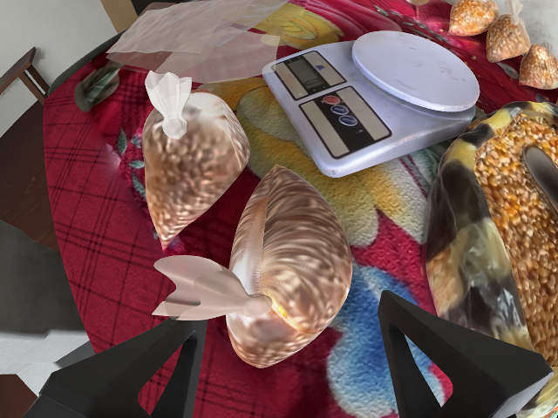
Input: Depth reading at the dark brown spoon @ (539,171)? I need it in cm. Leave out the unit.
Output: 15.6
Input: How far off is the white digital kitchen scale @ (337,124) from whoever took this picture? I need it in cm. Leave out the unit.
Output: 20.3
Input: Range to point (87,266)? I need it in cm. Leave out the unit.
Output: 18.7
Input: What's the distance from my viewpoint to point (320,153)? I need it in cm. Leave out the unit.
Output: 19.5
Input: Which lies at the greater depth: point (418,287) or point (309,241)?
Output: point (418,287)
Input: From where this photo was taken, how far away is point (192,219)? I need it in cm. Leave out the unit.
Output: 17.7
